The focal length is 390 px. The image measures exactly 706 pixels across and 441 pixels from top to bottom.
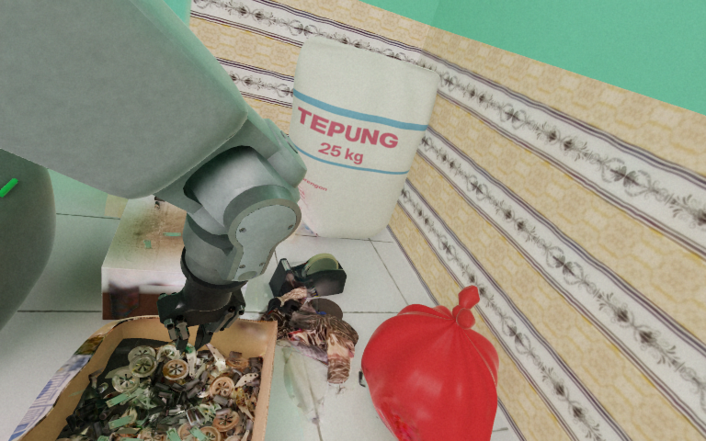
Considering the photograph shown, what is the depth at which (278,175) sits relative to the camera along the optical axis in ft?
0.974

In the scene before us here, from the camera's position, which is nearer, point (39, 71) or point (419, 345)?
point (39, 71)

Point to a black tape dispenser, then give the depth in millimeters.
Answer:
[280, 283], 844 millimeters

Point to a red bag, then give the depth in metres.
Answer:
(405, 365), 0.628 metres

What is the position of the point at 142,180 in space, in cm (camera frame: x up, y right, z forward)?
(2.3, -12.2, 22.8)

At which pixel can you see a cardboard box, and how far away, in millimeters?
[50,404], 446 millimeters

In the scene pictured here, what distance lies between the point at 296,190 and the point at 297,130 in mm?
719

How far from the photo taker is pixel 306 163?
1.016 m

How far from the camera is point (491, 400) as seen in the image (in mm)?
625

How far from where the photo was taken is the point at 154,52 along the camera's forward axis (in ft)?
0.579

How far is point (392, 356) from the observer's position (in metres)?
0.665

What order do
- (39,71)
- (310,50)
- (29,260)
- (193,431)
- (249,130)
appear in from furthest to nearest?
1. (310,50)
2. (29,260)
3. (193,431)
4. (249,130)
5. (39,71)

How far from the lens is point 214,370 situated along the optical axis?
2.122 ft

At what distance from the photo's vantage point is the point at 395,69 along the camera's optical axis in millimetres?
1024

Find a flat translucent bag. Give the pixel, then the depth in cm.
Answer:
(313, 385), 69.1 cm

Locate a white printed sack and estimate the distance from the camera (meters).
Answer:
[379,105], 1.001 meters

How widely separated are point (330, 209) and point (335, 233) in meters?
0.088

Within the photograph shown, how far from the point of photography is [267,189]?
11.18 inches

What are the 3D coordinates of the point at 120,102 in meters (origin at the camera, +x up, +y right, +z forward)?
(0.056, -0.109, 0.184)

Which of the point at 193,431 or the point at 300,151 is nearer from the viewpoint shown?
the point at 193,431

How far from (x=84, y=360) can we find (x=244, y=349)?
0.233 meters

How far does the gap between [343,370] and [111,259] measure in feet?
1.457
